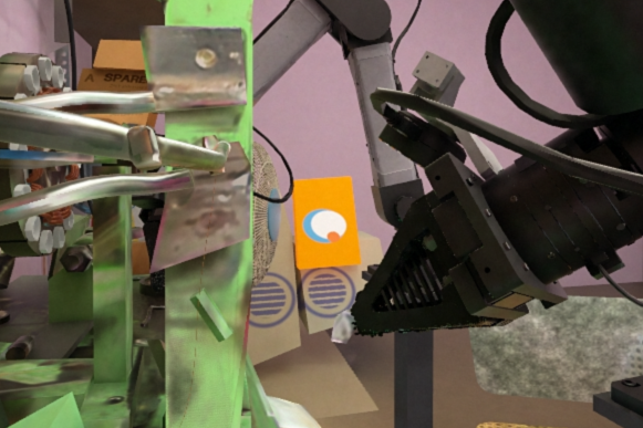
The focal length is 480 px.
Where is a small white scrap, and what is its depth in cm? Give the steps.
Position in the image: (345, 325)
Edge pixels: (341, 342), (347, 309)
Size in pixels = √((347 - 341)² + (342 - 309)²) = 34 px
True size ≈ 1.8 cm
Distance = focal length · true size / size in pixels = 480 · 1.8 / 34 = 25.4 cm
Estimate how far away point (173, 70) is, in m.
0.274
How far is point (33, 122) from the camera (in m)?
0.138
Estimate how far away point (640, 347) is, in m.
1.015
